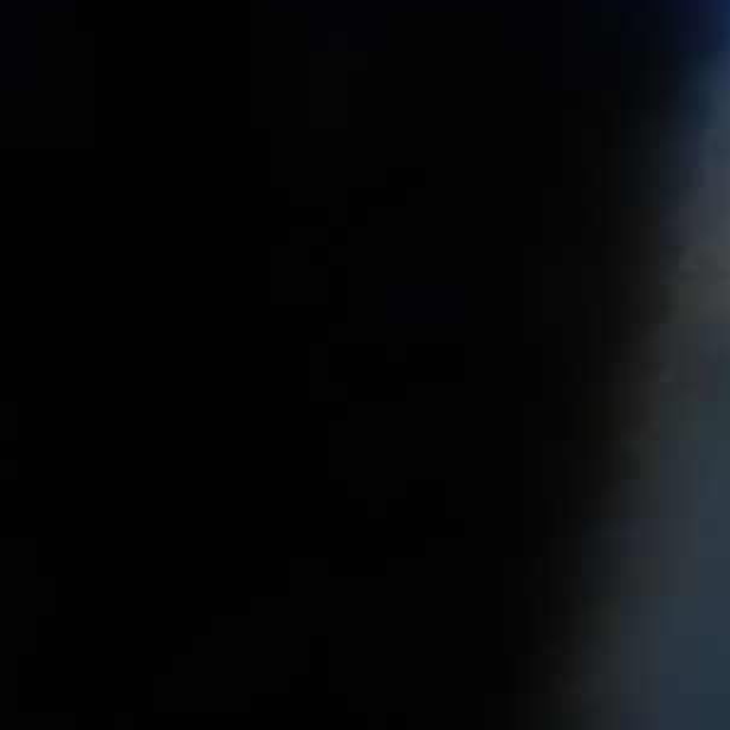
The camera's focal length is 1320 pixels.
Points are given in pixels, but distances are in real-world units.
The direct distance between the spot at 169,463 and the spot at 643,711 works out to 60.9 cm.
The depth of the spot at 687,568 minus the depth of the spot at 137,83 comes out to 39.4 cm.
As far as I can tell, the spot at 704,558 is 124.1 cm from the camera.
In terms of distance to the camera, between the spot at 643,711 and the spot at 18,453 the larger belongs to the spot at 643,711.
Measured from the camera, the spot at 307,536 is 113.9 cm away.
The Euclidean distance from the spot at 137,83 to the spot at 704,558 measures 70.1 cm.
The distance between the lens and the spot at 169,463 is 106.1 cm.
